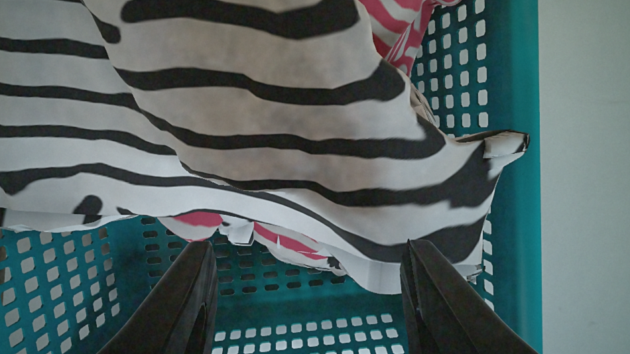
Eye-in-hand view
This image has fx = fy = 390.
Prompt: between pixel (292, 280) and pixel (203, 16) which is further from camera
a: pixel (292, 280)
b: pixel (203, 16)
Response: a: pixel (292, 280)

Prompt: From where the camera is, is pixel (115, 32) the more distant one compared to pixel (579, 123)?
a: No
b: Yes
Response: a: No

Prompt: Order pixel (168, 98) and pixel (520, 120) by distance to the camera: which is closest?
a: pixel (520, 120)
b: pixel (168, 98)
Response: b: pixel (168, 98)

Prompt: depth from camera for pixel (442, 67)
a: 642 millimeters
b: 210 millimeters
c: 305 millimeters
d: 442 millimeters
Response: b: 210 millimeters

